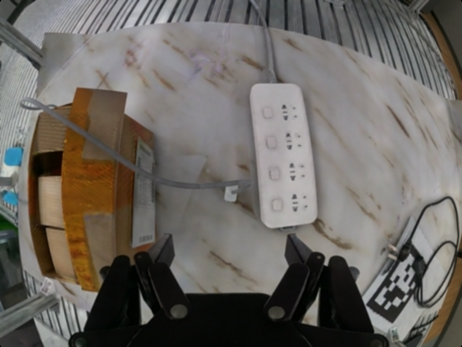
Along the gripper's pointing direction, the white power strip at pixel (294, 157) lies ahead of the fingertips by 118 mm.
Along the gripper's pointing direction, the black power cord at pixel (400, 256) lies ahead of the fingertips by 59 mm.
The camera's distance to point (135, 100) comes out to 295 mm.
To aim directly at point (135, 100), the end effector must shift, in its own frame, up.
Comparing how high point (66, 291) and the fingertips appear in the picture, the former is lower.
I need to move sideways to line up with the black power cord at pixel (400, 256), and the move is 293 mm to the right.
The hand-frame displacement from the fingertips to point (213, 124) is 25 mm to the left, 94 mm up and 161 mm forward.
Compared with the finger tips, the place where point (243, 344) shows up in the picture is lower.
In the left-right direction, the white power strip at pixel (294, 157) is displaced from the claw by 87 mm to the right.
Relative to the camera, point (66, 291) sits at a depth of 263 mm.
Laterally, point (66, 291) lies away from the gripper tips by 345 mm to the left.
